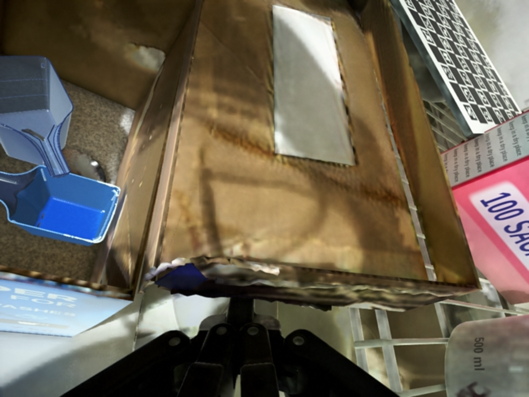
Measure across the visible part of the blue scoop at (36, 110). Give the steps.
True size ≈ 10.3 cm
Endpoints: (36, 55), (36, 164)
Size in the image = 164 − 55 = 109 px
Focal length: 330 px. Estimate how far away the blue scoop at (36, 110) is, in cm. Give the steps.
Depth = focal length × true size ÷ size in the image = 330 × 10.3 ÷ 109 = 31.2 cm
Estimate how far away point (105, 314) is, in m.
0.207
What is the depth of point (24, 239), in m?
0.309
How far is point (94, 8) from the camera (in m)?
0.321
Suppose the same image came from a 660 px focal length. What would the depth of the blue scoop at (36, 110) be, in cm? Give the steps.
Depth = focal length × true size ÷ size in the image = 660 × 10.3 ÷ 109 = 62.4 cm
